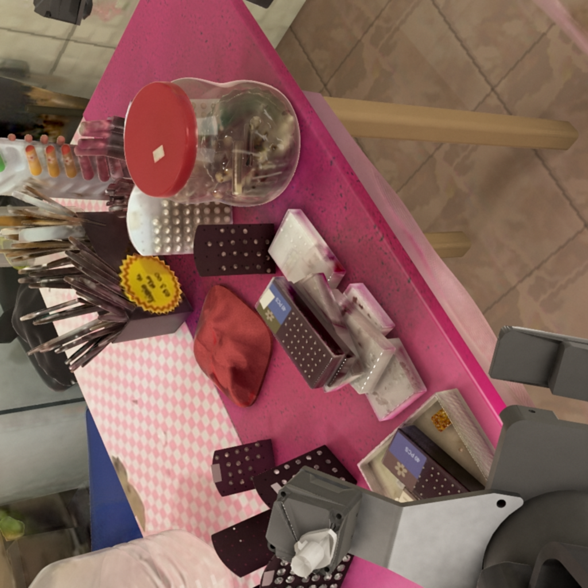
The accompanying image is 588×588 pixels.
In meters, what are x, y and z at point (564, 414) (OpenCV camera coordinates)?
(0.576, 0.257, 1.958)

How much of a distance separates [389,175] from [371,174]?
1.29m

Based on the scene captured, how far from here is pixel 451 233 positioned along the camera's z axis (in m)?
2.09

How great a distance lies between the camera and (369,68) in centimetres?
231.0

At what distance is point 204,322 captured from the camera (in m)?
1.14

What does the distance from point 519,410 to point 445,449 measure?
1.848 ft

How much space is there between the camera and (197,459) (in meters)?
1.22

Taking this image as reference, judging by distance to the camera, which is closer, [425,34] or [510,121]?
[510,121]

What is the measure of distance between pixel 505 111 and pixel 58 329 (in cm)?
109.7

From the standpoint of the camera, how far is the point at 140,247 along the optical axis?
1.08m

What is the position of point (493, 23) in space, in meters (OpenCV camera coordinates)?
(0.439, -0.595, 2.025)

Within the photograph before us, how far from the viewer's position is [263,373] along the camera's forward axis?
1092 mm

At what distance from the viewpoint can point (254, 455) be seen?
1.08 metres

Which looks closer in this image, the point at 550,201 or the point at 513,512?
the point at 513,512

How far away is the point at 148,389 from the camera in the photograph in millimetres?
1296

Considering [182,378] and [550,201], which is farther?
[550,201]

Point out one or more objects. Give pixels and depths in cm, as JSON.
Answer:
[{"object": "black stud case", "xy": [287, 310], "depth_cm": 92.3}, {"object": "white case", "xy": [401, 378], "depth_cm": 90.7}, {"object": "clear jar", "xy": [246, 126], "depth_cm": 96.4}, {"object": "black earring display stand", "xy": [243, 461], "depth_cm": 107.4}]

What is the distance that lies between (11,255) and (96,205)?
209 millimetres
